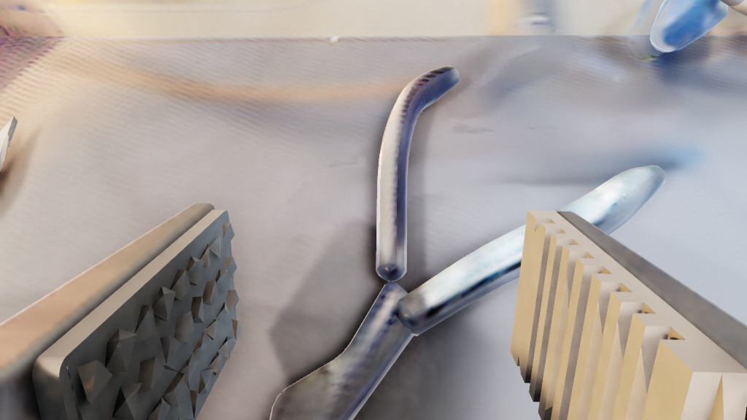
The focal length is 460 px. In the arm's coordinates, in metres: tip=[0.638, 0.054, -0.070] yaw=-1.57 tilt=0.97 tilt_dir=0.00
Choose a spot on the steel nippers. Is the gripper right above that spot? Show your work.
Steel nippers: at (454, 292)
Spot straight below the gripper: (379, 321)
Gap right in the image ≈ 0.013 m
Gap up in the image ≈ 0.005 m
Image right, in the arm's axes = (cos(yaw), sin(yaw)) = (cos(-1.57), sin(-1.57)) = (0.001, -1.000)
Image up, in the arm's axes = (-sin(yaw), cos(yaw)) = (1.000, 0.001)
Move = gap right × image right + gap up × image up = 0.013 × (0.001, -1.000) + 0.005 × (1.000, 0.001) = (0.005, -0.013) m
Target = tip + move = (0.638, 0.054) + (0.005, -0.013) = (0.643, 0.041) m
Distance to move = √(0.005² + (-0.013)²) = 0.014 m
Lined up (within 0.02 m)? 0.014 < 0.02, so yes
